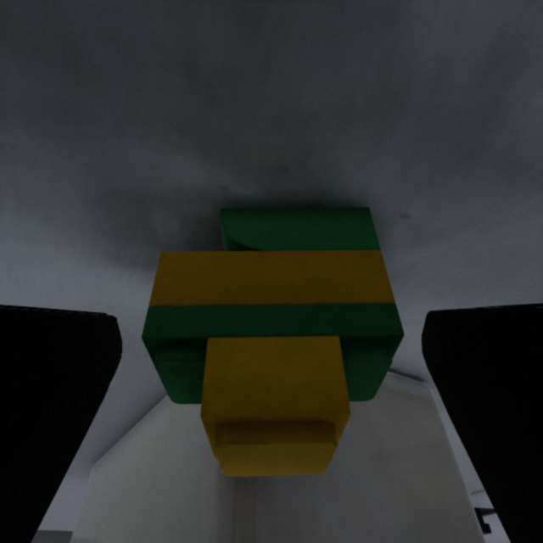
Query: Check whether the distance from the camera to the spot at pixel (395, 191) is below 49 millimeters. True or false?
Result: false
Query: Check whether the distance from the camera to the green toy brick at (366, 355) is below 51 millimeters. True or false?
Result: false
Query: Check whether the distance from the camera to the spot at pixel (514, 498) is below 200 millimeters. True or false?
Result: true
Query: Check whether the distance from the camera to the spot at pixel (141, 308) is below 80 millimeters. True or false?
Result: false
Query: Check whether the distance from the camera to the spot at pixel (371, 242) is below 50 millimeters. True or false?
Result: false
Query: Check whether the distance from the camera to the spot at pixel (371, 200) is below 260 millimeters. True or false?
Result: true
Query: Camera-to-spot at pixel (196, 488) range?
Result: 147 millimeters
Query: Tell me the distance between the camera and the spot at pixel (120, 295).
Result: 160 millimeters
